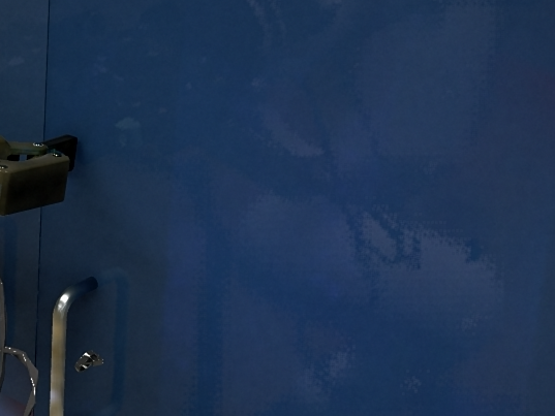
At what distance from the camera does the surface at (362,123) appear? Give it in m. 1.40
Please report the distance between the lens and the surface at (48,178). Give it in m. 1.48
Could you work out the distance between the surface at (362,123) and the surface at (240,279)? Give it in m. 0.15
